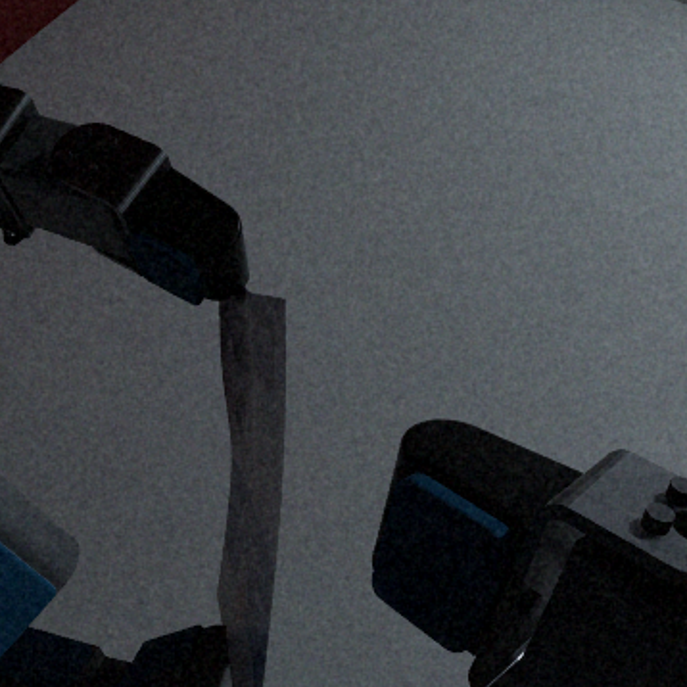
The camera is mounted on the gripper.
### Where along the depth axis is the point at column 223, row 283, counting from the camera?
6.8 inches

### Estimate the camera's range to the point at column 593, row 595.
3.2 inches

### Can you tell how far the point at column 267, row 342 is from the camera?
5.0 inches

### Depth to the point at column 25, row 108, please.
6.7 inches

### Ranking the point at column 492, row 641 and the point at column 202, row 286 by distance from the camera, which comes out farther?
the point at column 202, row 286

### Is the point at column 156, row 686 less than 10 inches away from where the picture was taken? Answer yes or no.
yes

